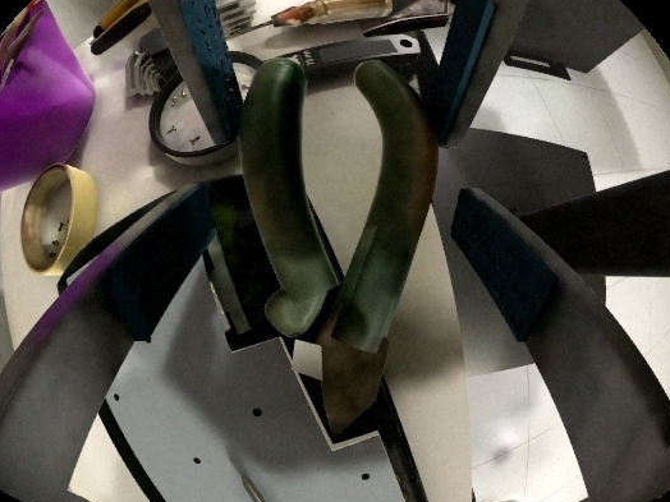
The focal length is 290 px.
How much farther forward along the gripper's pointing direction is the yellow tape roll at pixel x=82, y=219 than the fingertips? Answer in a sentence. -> Moving straight along its axis, the tool tip reaches the level of the yellow tape roll at pixel x=82, y=219 after 4.9 cm.
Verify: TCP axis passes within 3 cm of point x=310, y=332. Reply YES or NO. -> NO
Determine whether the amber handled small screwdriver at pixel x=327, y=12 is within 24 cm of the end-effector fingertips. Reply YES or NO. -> YES
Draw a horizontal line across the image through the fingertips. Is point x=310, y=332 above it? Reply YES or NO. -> NO.
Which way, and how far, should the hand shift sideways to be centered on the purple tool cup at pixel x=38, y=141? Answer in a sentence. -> Measured left/right from the fingertips, the purple tool cup at pixel x=38, y=141 sits 18.9 cm left.
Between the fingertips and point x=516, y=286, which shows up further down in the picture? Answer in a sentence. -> In the picture, point x=516, y=286 appears further down.
